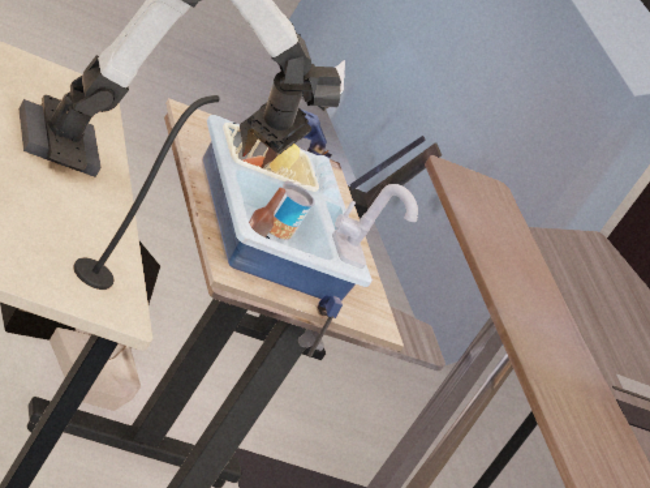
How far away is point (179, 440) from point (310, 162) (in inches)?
29.13

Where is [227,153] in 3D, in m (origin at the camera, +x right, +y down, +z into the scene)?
(-0.177, -0.164, 3.524)

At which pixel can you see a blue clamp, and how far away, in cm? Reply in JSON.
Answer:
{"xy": [327, 305], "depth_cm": 339.2}

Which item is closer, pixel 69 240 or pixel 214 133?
pixel 69 240

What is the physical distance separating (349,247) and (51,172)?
543 mm

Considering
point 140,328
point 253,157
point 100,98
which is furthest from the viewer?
point 253,157

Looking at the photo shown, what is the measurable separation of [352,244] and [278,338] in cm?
22.3

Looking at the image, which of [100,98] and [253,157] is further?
[253,157]

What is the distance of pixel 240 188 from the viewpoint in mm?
3523

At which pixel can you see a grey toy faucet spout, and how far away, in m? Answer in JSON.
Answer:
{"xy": [369, 215], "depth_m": 3.443}

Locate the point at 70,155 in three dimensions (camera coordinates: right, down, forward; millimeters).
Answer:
(-443, -153, 3382)

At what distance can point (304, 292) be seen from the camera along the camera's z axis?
3.434 meters

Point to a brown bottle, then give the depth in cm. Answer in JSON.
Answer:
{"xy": [261, 215], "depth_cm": 341.4}

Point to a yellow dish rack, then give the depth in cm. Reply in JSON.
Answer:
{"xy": [308, 179], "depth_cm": 359.9}

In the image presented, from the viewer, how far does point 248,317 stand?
4.661m

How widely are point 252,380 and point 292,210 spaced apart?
335 millimetres

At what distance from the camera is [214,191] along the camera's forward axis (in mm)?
3527

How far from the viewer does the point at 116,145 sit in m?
3.573

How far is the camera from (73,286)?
3.124 meters

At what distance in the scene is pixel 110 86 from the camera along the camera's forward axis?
3.374 meters

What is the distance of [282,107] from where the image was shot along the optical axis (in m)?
3.481
